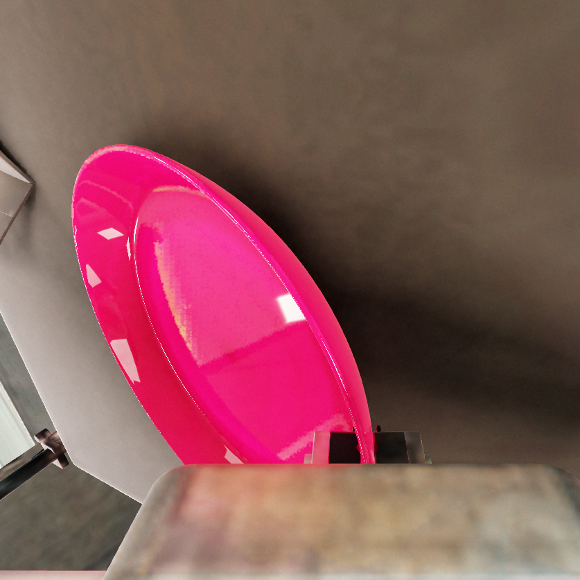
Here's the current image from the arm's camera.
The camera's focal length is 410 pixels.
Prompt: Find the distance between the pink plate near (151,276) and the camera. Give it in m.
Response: around 0.220 metres

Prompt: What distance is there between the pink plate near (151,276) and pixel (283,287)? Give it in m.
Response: around 0.102 metres

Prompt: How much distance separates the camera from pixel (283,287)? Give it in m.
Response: around 0.143 metres

